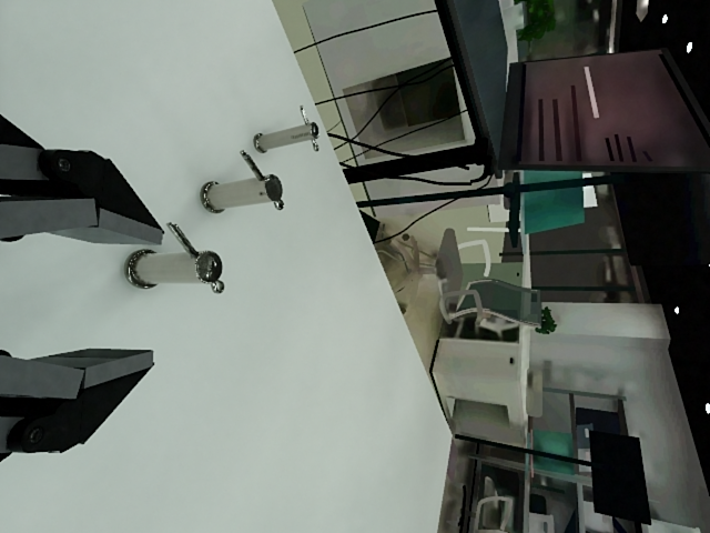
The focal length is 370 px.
Question: What is the two-direction offset between the gripper axis and the silver metal pin at x=269, y=138 (meters)? Number only. Count right and down as positive.
Answer: (+0.013, -0.145)

Question: On which side, left or right, of the fingers is point x=452, y=19?
Answer: right

Question: How far ahead, along the approach direction, is the silver metal pin at x=269, y=138 from the gripper fingers (meters)? Number only.
Answer: 0.172

Question: What is the distance that the fingertips are from point x=247, y=127 (meters)? Number only.
Answer: 0.233

Question: Using the camera on the wrist, should the hand be nudged up or down to point right at point x=204, y=228?
Answer: up

Question: For alignment with point x=452, y=19, how much vertical motion in the tool frame does the gripper need (meters)? Number only. Count down as positive.
Answer: -0.281

